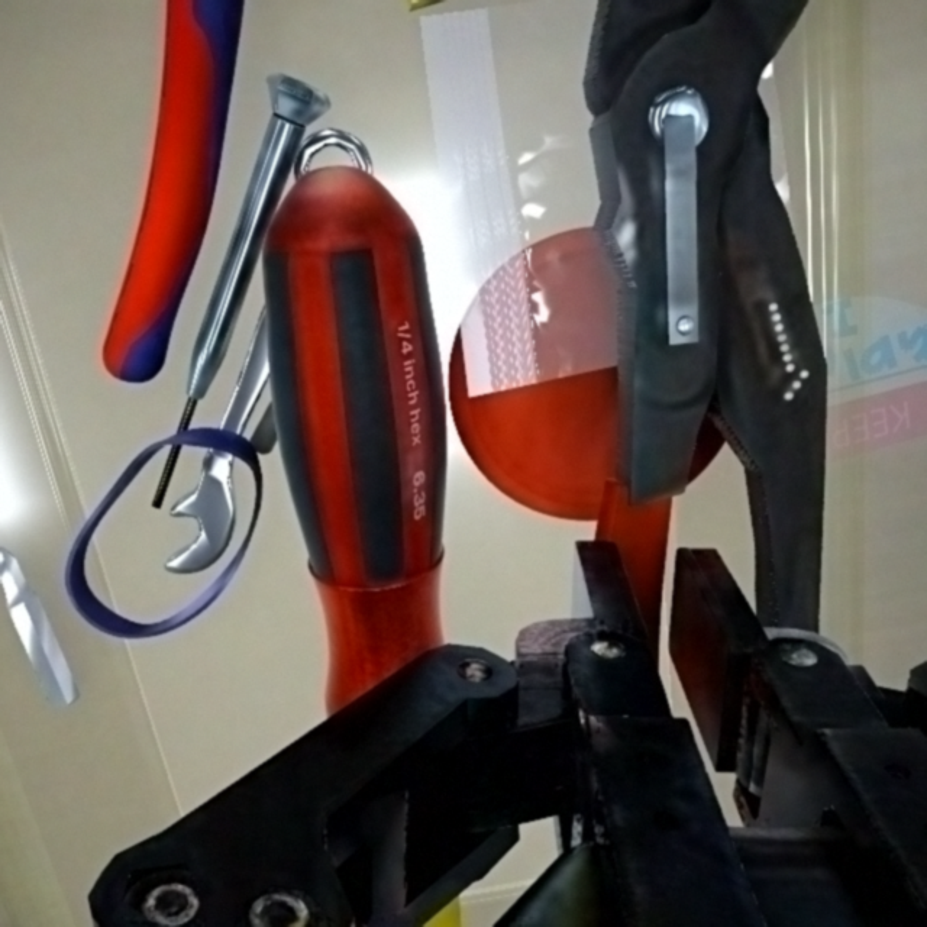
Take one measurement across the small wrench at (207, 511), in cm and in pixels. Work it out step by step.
Physical span ≈ 1.3 cm
Edge pixels: (171, 508), (235, 515)
Apparent span = √((235 - 171)² + (515 - 508)²) = 64 px
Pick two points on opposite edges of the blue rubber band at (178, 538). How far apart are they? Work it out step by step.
Physical span ≈ 3.0 cm
Edge pixels: (111, 488), (231, 578)
Apparent span = √((231 - 111)² + (578 - 488)²) = 150 px
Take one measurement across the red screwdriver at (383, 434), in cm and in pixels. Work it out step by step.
Physical span ≈ 3.0 cm
Edge pixels: (279, 449), (447, 425)
Apparent span = √((447 - 279)² + (449 - 425)²) = 170 px
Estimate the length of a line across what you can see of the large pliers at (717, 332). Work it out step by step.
Physical span ≈ 3.7 cm
Edge pixels: (617, 335), (818, 330)
Apparent span = √((818 - 617)² + (335 - 330)²) = 201 px
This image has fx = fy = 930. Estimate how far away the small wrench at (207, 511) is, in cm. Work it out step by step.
Distance from the camera = focal length × physical span / apparent span = 930 × 1.3 / 64 = 18.9 cm
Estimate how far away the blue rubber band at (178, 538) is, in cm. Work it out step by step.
Distance from the camera = focal length × physical span / apparent span = 930 × 3.0 / 150 = 18.6 cm
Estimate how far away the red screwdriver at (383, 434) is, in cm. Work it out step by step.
Distance from the camera = focal length × physical span / apparent span = 930 × 3.0 / 170 = 16.4 cm
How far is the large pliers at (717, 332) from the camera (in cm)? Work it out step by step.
Distance from the camera = focal length × physical span / apparent span = 930 × 3.7 / 201 = 17.1 cm
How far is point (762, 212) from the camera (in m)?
0.159
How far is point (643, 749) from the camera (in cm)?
9.7
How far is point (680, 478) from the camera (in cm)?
16.5
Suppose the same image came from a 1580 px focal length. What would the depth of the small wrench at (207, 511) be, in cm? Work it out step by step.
Distance from the camera = focal length × physical span / apparent span = 1580 × 1.3 / 64 = 32.1 cm
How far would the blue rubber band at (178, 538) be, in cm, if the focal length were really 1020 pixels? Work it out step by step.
Distance from the camera = focal length × physical span / apparent span = 1020 × 3.0 / 150 = 20.4 cm
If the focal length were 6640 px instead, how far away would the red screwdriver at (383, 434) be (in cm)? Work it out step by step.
Distance from the camera = focal length × physical span / apparent span = 6640 × 3.0 / 170 = 117.2 cm
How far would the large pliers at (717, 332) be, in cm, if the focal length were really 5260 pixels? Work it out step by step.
Distance from the camera = focal length × physical span / apparent span = 5260 × 3.7 / 201 = 96.8 cm
